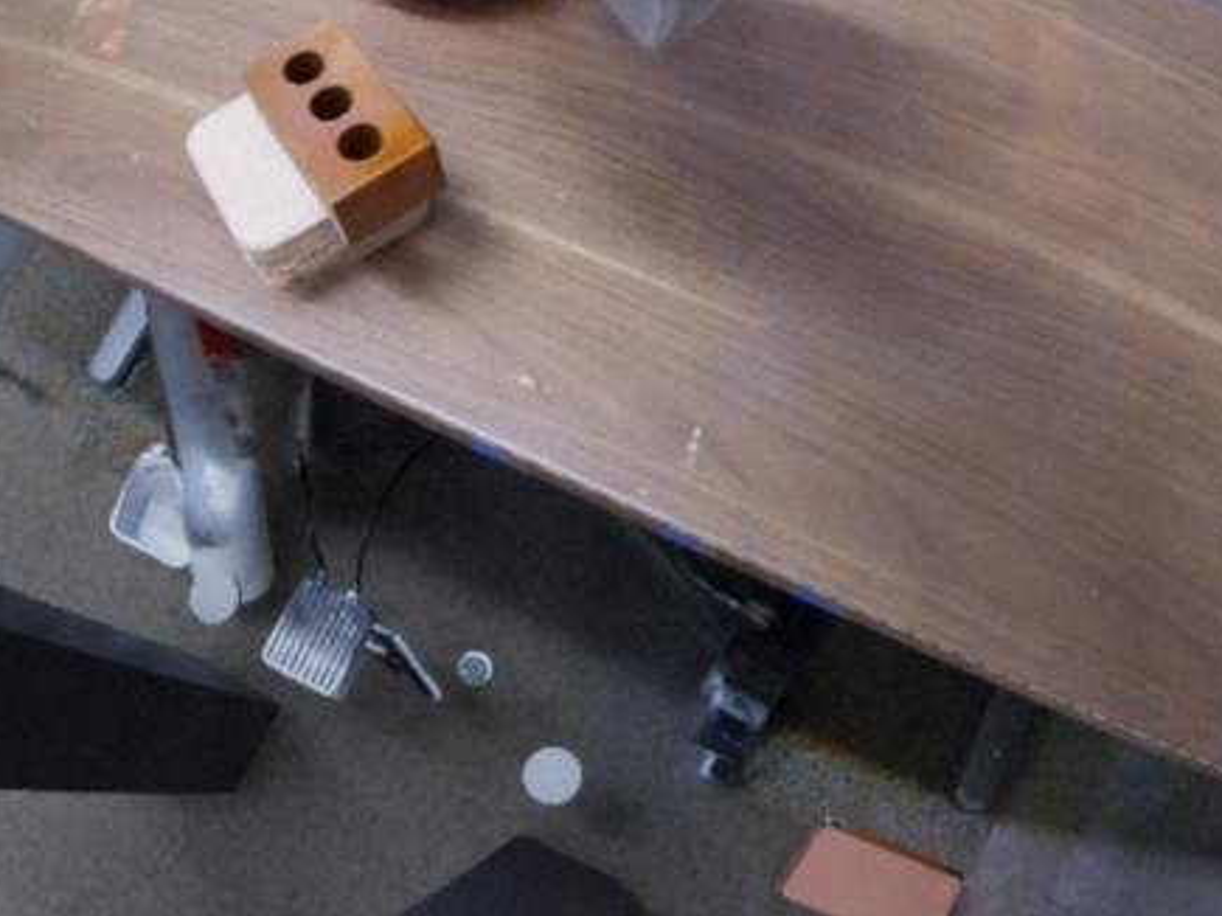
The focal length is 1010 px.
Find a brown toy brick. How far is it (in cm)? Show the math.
Location: (372, 127)
Endpoints: (292, 163), (395, 92)
Span in the image = sqrt((395 - 292)**2 + (163 - 92)**2) = 125 px
Real span ~ 5.8 cm
Distance = focal length * real span / span in the image = 1010 * 5.8 / 125 = 46.9 cm
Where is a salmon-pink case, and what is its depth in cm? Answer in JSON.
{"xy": [883, 880], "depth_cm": 105.2}
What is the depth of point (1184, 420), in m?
0.429
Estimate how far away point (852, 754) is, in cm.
117.1
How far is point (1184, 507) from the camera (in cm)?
41.4
